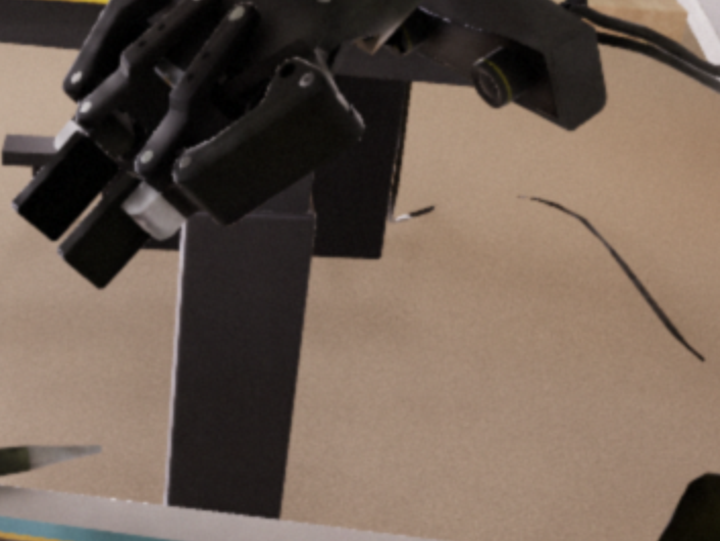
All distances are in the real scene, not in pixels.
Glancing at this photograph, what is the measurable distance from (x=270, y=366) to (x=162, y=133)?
2.459 ft

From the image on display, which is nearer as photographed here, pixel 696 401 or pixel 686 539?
pixel 686 539

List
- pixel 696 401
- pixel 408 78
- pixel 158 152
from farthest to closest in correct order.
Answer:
pixel 696 401
pixel 408 78
pixel 158 152

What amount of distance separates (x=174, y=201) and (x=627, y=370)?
1.602 metres

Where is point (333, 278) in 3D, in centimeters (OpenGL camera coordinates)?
(-4.2, -1.3, -214.7)

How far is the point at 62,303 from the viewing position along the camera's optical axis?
6.528 feet

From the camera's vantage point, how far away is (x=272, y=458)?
4.061 ft

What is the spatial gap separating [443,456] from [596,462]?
7.88 inches

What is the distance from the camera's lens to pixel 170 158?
1.470ft

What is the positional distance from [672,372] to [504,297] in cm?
29.8

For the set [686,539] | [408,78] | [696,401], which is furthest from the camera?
[696,401]

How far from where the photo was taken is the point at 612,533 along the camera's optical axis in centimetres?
162.0

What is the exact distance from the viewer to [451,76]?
3.506ft

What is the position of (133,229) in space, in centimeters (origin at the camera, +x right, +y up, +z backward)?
(-7.7, 1.4, -45.8)

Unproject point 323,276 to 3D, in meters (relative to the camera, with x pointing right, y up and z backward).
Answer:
(-0.058, -0.010, -2.150)

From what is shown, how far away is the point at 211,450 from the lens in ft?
4.016

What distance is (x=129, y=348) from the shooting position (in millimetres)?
1893

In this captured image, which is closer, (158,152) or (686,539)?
(686,539)

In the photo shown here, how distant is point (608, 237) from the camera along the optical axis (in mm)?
2390

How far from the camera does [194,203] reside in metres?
0.449

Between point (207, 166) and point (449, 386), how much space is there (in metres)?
1.479

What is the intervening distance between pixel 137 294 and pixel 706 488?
67.66 inches
